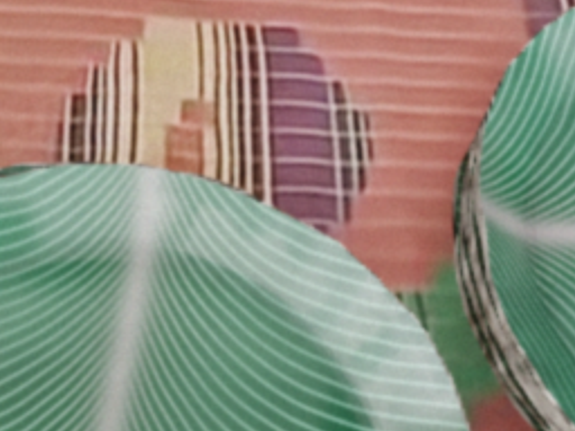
Q: How far into the scene is the green plate located at [497, 355], counting from the camera, in inches? Tell me briefly.
A: About 16.5 in from the camera.
Q: Is point [364, 333] less than 35 in out from the lens?
A: yes
Q: What is the distance between the camera and point [506, 306], in inches? Tell me briefly.
A: 16.0 in, roughly.
Q: What is the depth value of point [263, 259], in inches? Tell me briefly.
A: Maybe 16.6 in.
Q: Kindly provide the distance between the green plate located at [497, 355] and point [349, 353]. Give it in inches. Answer in a sentence.
A: It comes to 2.7 in.
Q: Length of the straight line joining point [506, 306] and point [308, 337], in inches? Tell me briefly.
A: About 3.5 in.
Q: For this image, is point [144, 380] less than 10 in away from the camera?
A: no
